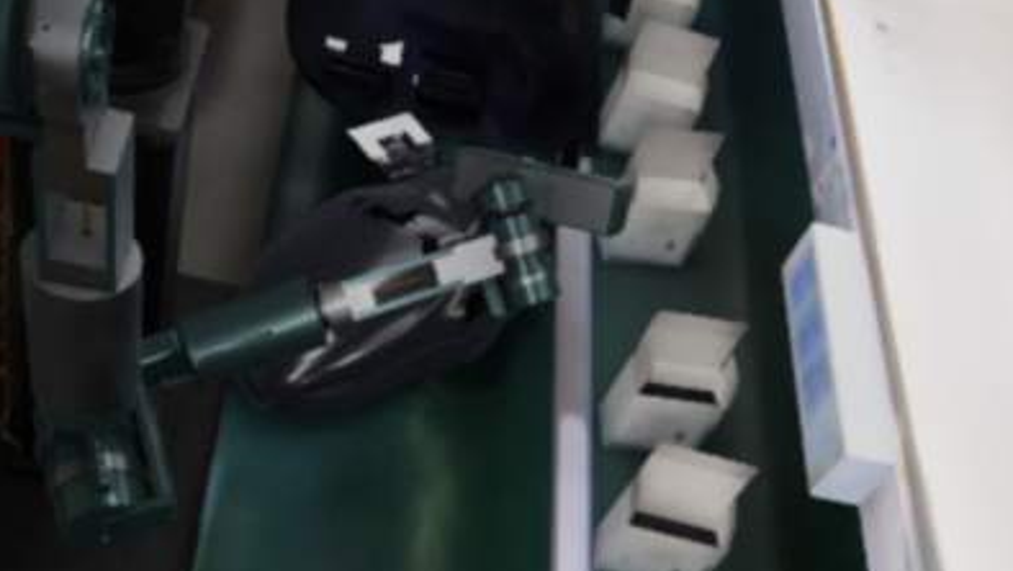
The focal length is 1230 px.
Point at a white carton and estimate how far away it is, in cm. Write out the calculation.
Location: (680, 153)
Edge pixels: (638, 261), (694, 131)
Size in pixels = √((694 − 638)² + (261 − 131)²) = 142 px
Real size ≈ 16.4 cm
Distance = focal length × real size / size in pixels = 1230 × 16.4 / 142 = 142.1 cm
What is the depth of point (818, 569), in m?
1.30
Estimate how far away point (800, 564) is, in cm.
129.3
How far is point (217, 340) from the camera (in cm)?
87.9
